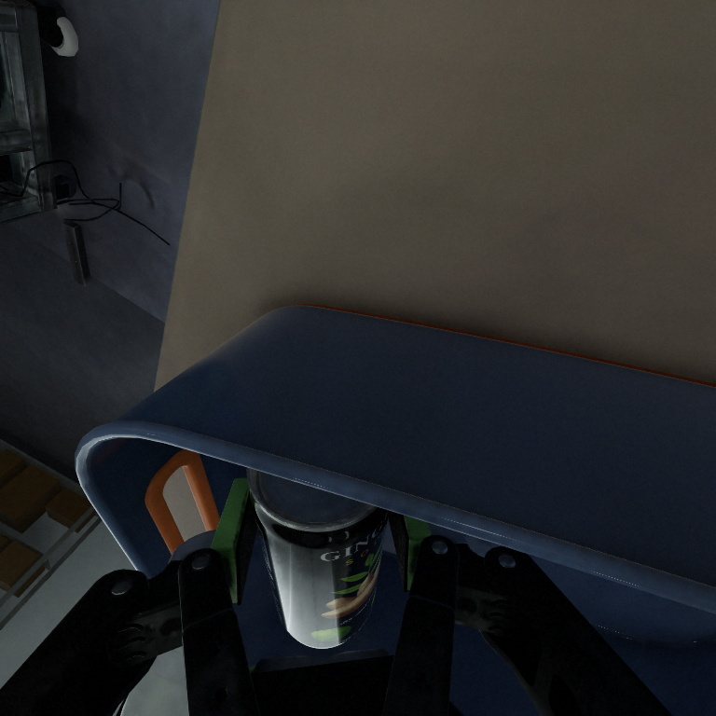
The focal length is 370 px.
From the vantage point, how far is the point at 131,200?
1.255 m

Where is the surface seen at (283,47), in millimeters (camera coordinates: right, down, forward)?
(-22, -91, 110)

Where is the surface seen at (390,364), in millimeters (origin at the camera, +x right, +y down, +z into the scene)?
(10, 2, 117)

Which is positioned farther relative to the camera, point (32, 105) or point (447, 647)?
point (32, 105)

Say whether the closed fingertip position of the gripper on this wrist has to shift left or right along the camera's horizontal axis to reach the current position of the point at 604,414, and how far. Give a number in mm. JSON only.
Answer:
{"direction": "right", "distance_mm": 82}

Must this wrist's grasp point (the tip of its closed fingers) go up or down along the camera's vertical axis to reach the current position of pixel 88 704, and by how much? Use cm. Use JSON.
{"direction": "down", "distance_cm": 2.9}

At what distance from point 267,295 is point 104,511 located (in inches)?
3.91

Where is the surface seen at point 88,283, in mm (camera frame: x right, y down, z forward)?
(-1101, -302, 1528)

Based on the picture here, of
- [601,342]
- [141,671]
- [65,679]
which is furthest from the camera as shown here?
[601,342]

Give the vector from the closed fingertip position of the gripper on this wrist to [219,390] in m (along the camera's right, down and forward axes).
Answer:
(-0.023, -0.047, -0.057)

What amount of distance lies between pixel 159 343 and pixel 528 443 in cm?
180.0

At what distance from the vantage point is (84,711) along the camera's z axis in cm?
8.3

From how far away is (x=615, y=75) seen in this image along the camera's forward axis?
0.092 meters

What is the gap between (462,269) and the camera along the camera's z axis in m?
0.131

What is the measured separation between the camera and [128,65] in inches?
39.67

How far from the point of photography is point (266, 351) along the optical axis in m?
0.120

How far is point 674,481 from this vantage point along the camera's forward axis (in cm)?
8.4

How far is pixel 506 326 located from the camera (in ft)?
0.452

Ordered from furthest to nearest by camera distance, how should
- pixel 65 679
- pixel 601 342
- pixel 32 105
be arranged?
pixel 32 105 → pixel 601 342 → pixel 65 679

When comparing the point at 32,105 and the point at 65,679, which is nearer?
the point at 65,679

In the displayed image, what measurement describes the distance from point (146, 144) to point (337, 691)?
4.624ft

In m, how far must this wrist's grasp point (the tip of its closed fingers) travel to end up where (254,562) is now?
0.115

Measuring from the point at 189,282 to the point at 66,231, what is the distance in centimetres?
161.4

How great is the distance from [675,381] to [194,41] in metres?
1.235

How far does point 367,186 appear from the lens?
0.125 meters

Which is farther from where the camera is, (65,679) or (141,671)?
(141,671)

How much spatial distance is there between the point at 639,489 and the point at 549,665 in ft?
0.156
